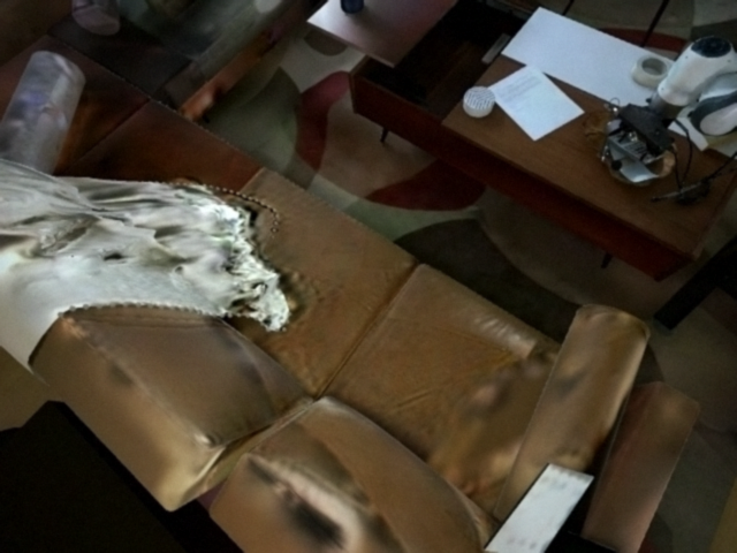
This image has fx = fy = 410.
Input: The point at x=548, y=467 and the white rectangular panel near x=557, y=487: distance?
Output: 0.04 metres or so.
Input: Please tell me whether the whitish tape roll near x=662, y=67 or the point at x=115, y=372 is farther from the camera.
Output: The whitish tape roll near x=662, y=67, it's more distant.
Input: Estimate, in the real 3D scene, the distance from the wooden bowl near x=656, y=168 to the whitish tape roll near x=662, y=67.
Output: Around 0.44 metres.
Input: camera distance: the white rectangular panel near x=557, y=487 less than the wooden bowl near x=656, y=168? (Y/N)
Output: Y
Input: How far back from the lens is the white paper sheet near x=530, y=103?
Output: It's roughly 1.45 metres from the lens.
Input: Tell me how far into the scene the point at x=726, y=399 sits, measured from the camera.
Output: Its depth is about 1.43 metres.
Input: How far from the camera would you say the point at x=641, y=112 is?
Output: 1.05 metres, roughly.
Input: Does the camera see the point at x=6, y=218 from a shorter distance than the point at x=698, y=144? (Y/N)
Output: Y
